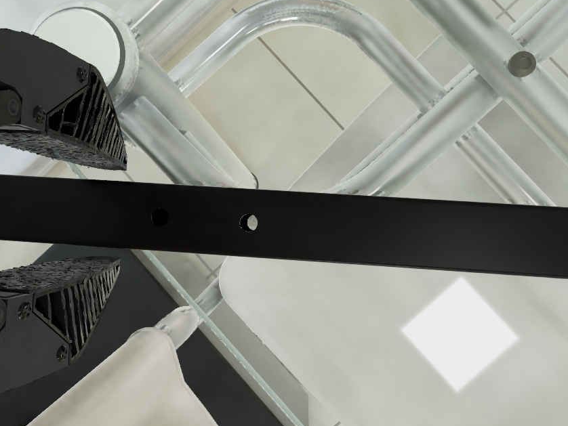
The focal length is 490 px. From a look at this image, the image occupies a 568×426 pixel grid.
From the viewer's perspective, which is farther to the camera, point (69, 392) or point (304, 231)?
point (69, 392)

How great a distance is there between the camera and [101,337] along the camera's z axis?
67.7cm

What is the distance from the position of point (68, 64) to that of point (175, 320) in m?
0.220

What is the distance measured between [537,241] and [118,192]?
15.1 cm

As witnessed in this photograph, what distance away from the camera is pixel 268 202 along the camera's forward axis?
0.179 meters

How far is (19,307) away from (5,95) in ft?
0.172

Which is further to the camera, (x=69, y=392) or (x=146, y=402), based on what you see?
(x=146, y=402)

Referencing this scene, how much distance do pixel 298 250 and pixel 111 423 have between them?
137mm

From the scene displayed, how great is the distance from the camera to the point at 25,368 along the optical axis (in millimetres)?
127

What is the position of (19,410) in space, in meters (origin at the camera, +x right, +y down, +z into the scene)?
(-0.370, 0.277, 0.680)

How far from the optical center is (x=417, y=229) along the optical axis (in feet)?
0.581

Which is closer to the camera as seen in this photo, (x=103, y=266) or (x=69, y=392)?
(x=103, y=266)

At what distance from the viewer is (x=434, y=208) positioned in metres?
0.177

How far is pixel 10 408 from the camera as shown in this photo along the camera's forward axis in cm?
68.1

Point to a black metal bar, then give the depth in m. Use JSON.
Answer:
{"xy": [104, 220], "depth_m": 0.181}

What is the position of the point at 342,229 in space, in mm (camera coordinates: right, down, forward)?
(21, 6, 178)

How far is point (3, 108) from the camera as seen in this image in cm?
11.2

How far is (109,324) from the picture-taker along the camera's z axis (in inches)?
26.65
